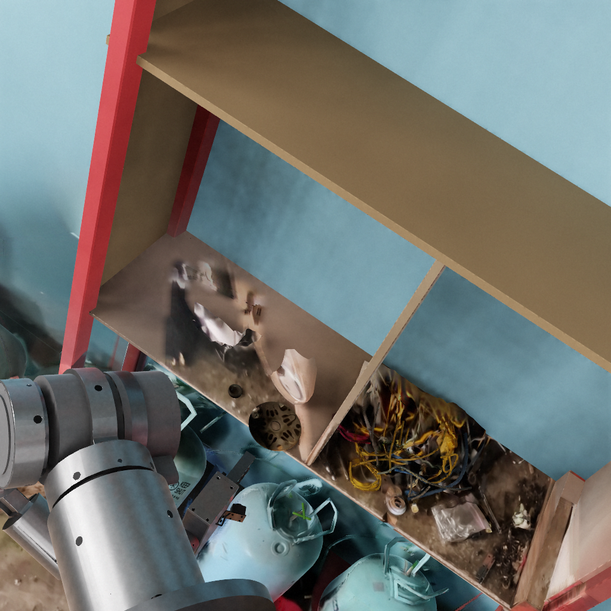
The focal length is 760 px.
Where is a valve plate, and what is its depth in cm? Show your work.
Location: (263, 427)
Opposite edges: (248, 426), (301, 426)
Apparent size = 301 − 248 = 53 px
Real size ≈ 10.3 cm
Distance from the camera = focal length × real size / apparent size = 760 × 10.3 / 53 = 147.7 cm
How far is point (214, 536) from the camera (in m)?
1.87
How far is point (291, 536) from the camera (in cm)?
179.0
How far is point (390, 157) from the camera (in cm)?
106.9
